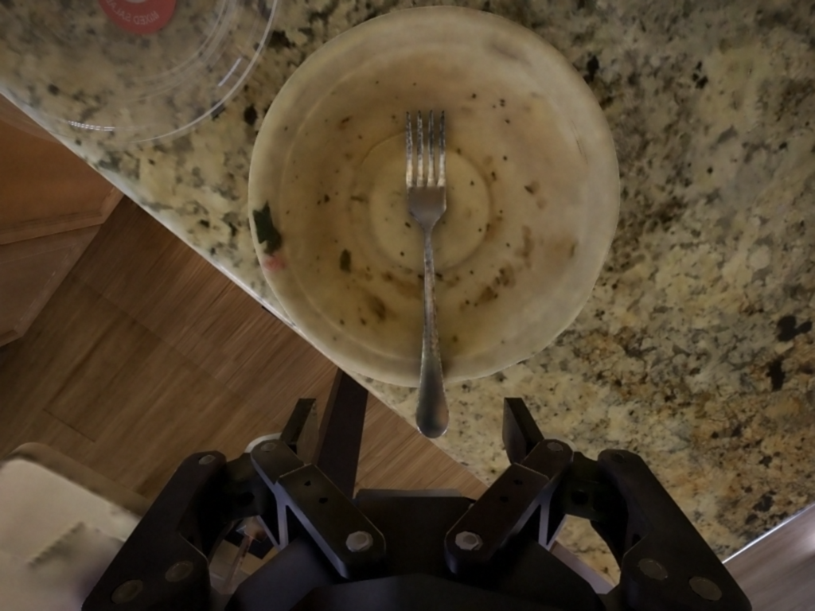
> How should the TCP move vertically in its camera image, up or down, to point straight at the point at (398,287)?
Up, toward the point at (398,287).
> Tell me the horizontal and vertical moves to align the end effector with the point at (720,487).
28.3cm right and 16.1cm down, then it's aligned.
> How far laterally do the gripper fingers have to travel to be aligned with the point at (398,287)?
About 0.8cm left, I think.
> Forward gap along the approach axis between gripper tips and the silver fork located at (434,395)?
Approx. 5.9cm.
> Is the silver fork located at (434,395) to the gripper's left or to its right?
Going by the photo, right.
> Do you need to move left to be aligned with the point at (573,274)?
no
